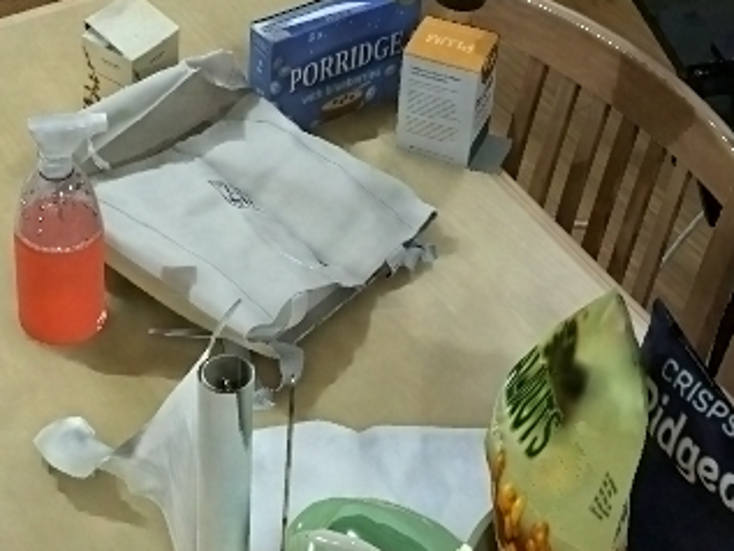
Is the spray bottle @ [45, 221] nearer the camera than the green plastic bag @ [346, 549], or is it the reverse?
=> The green plastic bag is closer to the camera.
Let me know how far beyond the roll @ [186, 431] the spot at [392, 121] sits along the viewing direction.
=> About 0.57 meters further away.
Which of these is closer to the viewer: the spot at [577, 158] or the spot at [228, 447]?
=> The spot at [228, 447], I think.
Depth of the spot at [230, 517] from the viewer?
=> About 1.75 meters from the camera.
For the spot at [515, 403] and the spot at [350, 49], whose distance to the camera is larger?
=> The spot at [350, 49], it's more distant.
Find the depth of the spot at [431, 357].
=> Depth: 2.10 meters.
Estimate the distance that separates the spot at [228, 447] and the roll @ [186, 431].
=> 0.12 meters or so.
